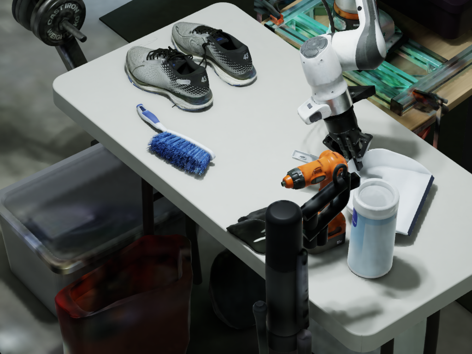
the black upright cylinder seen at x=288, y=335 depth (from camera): 4.19 meters
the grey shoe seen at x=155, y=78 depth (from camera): 4.76 meters
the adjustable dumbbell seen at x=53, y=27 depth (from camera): 5.11 meters
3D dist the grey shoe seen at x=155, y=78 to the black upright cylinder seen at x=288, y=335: 0.90 meters
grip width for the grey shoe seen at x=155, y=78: 0.12 meters
